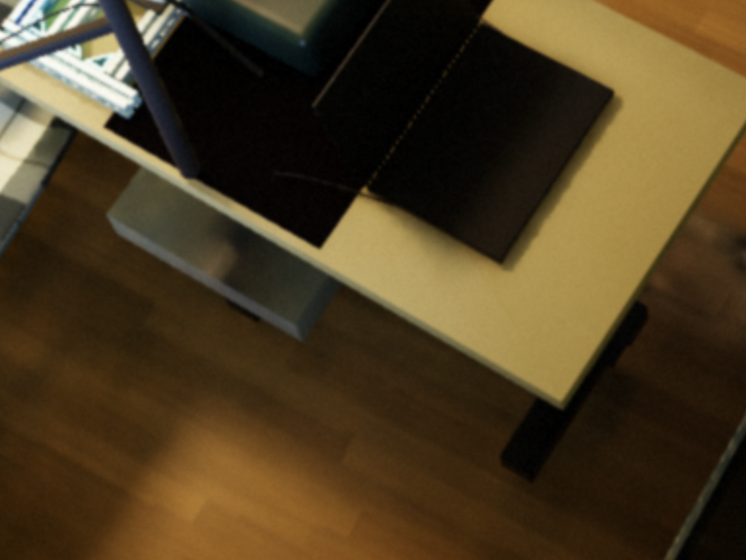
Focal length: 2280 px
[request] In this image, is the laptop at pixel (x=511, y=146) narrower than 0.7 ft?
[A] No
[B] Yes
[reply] A
